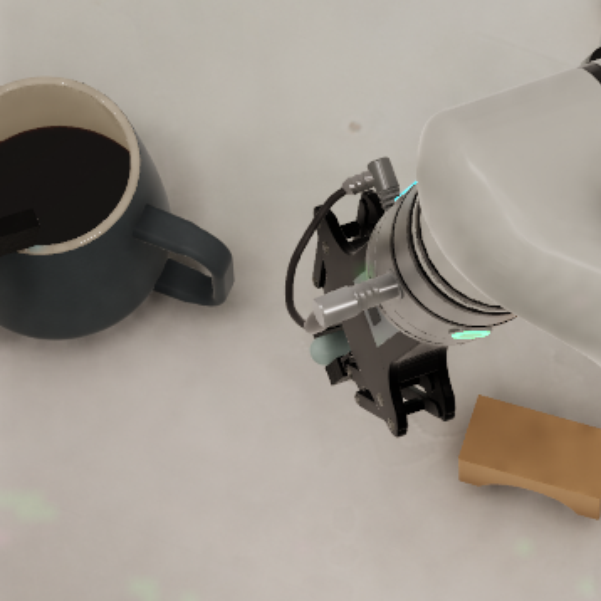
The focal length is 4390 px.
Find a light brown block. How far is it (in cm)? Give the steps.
Location: (531, 464)
Edges: (529, 490), (550, 415)
Span in pixels = sqrt((550 - 529)^2 + (490 - 415)^2) = 78 px
Actual span: about 3.1 cm
Distance from the camera = focal length * actual span / span in pixels = 4390 * 3.1 / 78 = 174.5 cm
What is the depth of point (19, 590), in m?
1.75
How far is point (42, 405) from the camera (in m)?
1.78
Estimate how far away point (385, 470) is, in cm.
177.4
